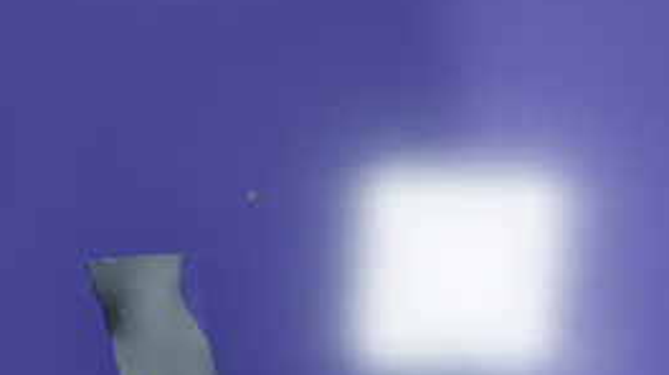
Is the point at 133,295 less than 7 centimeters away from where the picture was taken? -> No
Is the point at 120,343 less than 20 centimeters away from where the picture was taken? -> Yes
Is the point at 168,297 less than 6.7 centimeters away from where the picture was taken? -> No
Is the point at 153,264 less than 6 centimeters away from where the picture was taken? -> No
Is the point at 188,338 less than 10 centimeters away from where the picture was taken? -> No
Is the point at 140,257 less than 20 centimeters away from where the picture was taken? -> Yes
